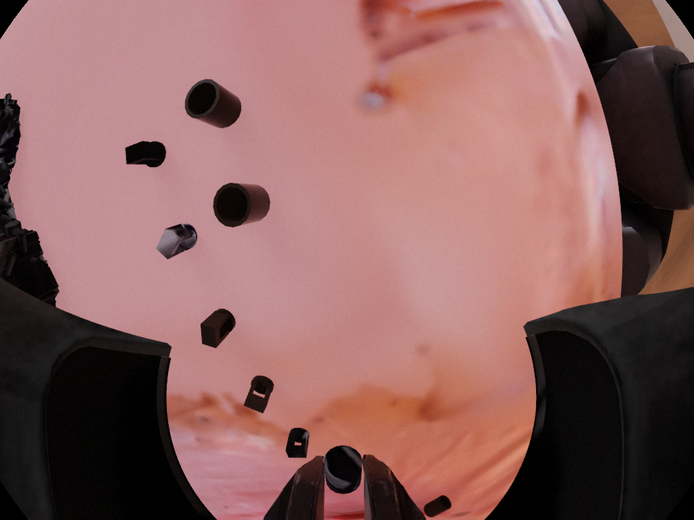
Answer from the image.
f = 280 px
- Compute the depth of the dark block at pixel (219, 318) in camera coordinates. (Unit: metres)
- 0.110 meters
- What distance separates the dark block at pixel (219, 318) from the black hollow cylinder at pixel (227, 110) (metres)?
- 0.083 meters
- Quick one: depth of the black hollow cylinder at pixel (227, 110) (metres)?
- 0.083 meters
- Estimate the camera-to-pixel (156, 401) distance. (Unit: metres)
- 0.012 meters
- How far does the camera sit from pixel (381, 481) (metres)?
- 0.066 meters
